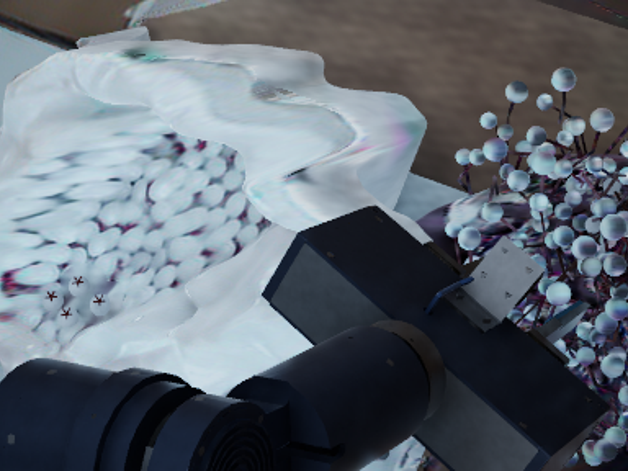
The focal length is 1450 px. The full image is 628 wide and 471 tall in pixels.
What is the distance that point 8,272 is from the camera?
98.3 centimetres

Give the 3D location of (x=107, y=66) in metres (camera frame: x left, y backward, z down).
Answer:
(0.131, -0.925, -0.107)

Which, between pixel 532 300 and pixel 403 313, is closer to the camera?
pixel 403 313

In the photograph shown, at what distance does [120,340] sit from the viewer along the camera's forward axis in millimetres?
949

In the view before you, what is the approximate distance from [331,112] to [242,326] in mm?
151

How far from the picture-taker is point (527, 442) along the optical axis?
0.654 m

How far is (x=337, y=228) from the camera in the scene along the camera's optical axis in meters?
0.720

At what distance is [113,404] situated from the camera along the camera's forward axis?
560mm

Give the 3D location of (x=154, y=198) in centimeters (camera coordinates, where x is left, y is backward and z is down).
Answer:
(10.9, -100.0, -2.5)

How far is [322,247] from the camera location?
69.8 centimetres

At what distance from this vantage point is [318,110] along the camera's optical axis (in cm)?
93.8

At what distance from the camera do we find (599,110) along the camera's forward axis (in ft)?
2.954

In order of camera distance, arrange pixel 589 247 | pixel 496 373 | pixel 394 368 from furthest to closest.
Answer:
1. pixel 589 247
2. pixel 496 373
3. pixel 394 368

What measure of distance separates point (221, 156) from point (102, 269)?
0.112 metres

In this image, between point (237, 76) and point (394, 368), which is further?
point (237, 76)

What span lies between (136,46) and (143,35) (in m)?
0.145

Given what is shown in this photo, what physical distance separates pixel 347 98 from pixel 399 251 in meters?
0.243

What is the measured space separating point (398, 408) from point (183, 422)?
0.383 feet

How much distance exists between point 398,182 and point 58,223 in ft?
0.775

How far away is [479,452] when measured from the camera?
0.669m

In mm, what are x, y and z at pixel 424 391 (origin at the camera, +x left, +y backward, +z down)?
(-49, -647, 70)

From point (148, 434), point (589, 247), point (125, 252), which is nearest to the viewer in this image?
point (148, 434)
